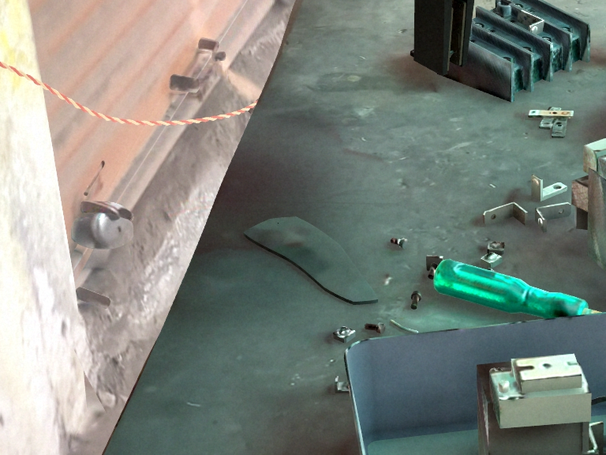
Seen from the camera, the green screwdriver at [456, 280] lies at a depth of 95.2 cm.
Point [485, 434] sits 79.9 cm from the camera.
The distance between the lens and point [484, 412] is 79.7 cm.
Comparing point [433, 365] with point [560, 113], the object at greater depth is point [560, 113].
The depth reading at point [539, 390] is 76.6 cm.
